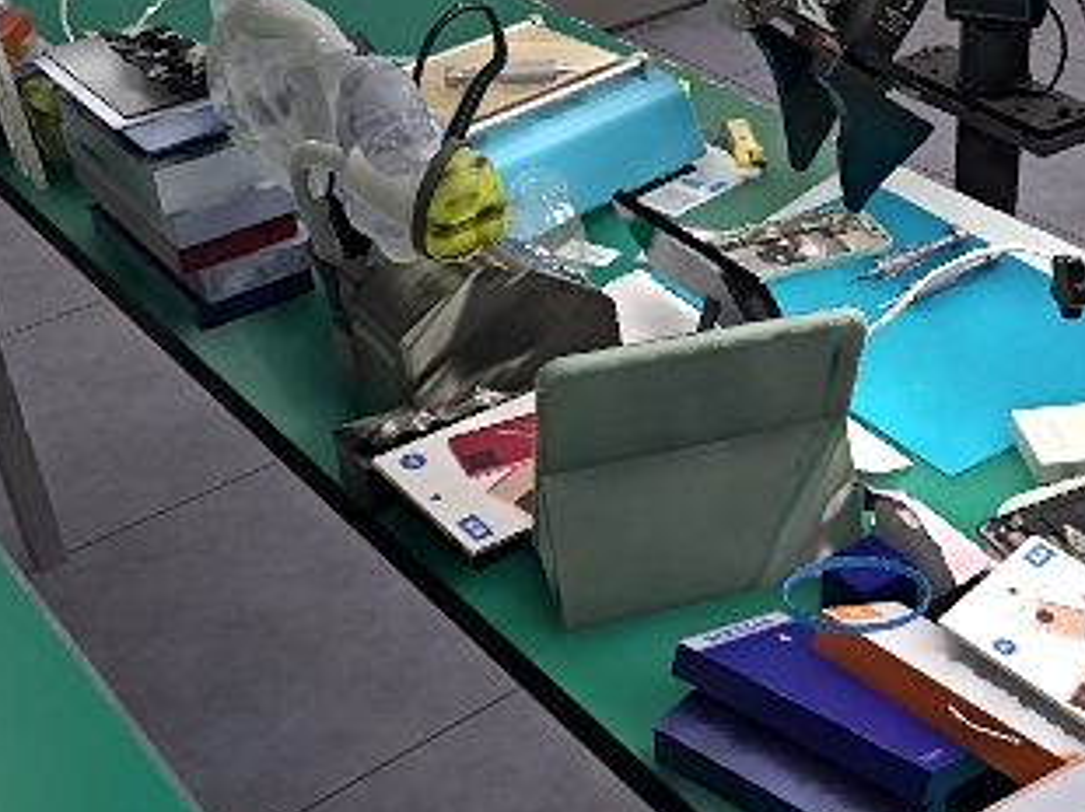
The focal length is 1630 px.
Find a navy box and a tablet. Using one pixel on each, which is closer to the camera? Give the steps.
Navy box: at (894, 754), depth ≈ 73.6 cm
Tablet: at (764, 484), depth ≈ 90.0 cm
Comparison: 73.6 < 90.0
Closer to the camera: navy box
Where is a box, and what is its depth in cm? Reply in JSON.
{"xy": [260, 201], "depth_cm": 114.1}
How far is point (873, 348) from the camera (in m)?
1.117
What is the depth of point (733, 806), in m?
0.783
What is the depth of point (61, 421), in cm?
237.1
